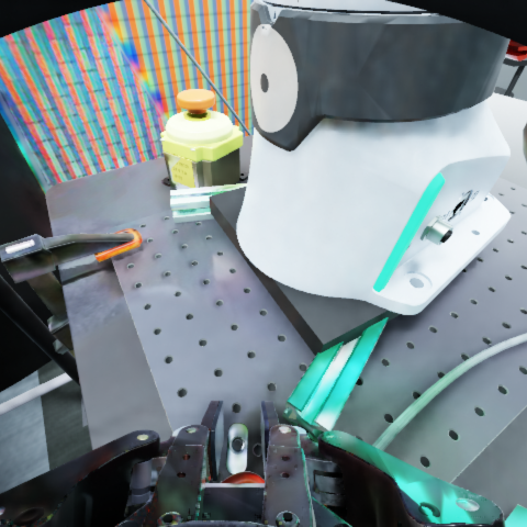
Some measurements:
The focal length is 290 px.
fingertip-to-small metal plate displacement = 0.2 centimetres to the left; 0.8 centimetres down; 0.7 centimetres forward.
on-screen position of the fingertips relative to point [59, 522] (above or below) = Above.
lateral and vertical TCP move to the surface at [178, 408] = 3.8 centimetres to the left; 0.1 centimetres up.
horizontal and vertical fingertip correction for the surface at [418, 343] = 12.5 centimetres to the right; 3.6 centimetres up.
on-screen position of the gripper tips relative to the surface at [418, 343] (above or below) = Below.
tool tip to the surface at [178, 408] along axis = 1.6 centimetres.
